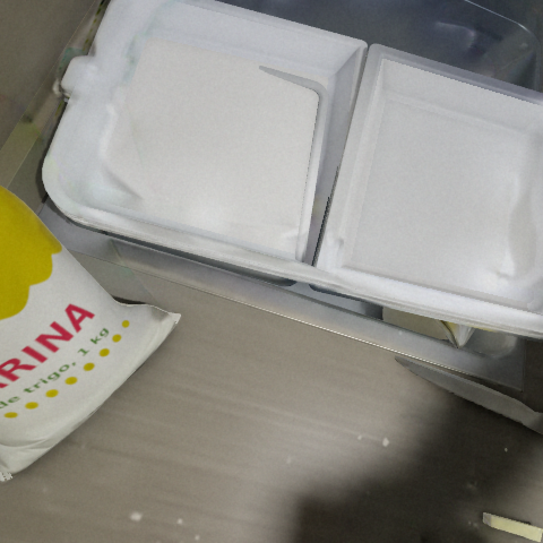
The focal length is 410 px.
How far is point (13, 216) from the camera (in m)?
0.202
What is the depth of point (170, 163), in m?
0.348
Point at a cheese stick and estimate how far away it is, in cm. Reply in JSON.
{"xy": [494, 520], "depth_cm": 33.3}
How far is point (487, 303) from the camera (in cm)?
34.5
